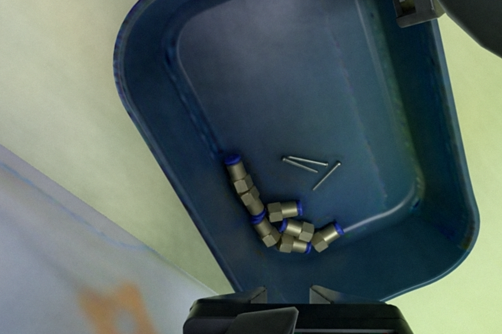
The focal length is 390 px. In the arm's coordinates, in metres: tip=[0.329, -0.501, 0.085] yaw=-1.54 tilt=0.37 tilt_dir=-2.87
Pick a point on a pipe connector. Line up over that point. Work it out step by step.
Pipe connector: pixel (237, 177)
Spot straight below the gripper: (271, 180)
Offset right in the picture ~ -0.026 m
Offset up in the picture ~ 0.012 m
Picture right, in the arm's axes = (cos(yaw), sin(yaw)) = (cos(-1.54), sin(-1.54)) = (0.031, -1.000)
Picture up, in the arm's axes = (-sin(yaw), cos(yaw)) = (1.000, 0.031)
Move = offset right * picture right + offset up * picture up = -0.026 * (0.031, -1.000) + 0.012 * (1.000, 0.031) = (0.011, 0.026) m
Target = tip + move = (0.329, -0.501) + (0.011, 0.026) = (0.340, -0.475) m
Distance to move = sqrt(0.011**2 + 0.026**2) = 0.028 m
Already lined up (within 0.02 m)? 0.028 >= 0.02, so no
